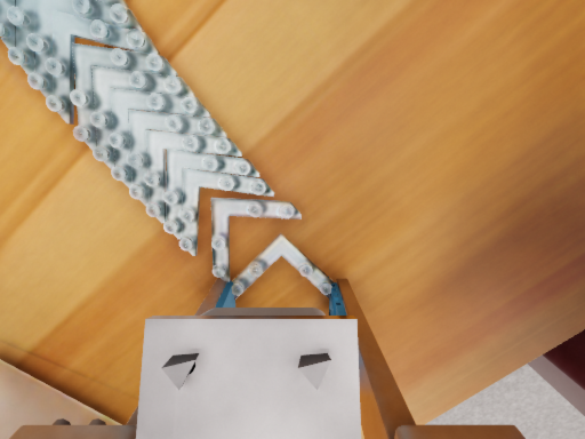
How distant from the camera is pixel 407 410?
0.223 feet

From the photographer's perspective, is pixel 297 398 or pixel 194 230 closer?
pixel 297 398

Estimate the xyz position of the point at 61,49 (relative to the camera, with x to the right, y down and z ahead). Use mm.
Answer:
(-93, -68, 107)

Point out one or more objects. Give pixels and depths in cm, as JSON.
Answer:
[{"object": "bracket", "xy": [291, 255], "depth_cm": 13.0}]

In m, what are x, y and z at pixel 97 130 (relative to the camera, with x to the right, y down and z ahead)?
(-0.084, -0.038, 0.115)

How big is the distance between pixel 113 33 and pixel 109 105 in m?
0.027

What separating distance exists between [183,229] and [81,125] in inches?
2.39

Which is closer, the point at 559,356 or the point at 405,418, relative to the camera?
the point at 405,418

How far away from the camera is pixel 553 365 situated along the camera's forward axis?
0.214m

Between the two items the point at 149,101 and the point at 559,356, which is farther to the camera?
the point at 559,356

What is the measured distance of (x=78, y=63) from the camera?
4.26 inches

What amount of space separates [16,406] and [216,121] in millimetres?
172

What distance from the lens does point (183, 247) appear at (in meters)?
0.125

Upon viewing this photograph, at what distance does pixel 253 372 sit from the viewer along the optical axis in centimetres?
3.3

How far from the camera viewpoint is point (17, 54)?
10.4 centimetres

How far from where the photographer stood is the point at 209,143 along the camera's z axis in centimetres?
11.6

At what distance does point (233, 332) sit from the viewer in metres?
0.034
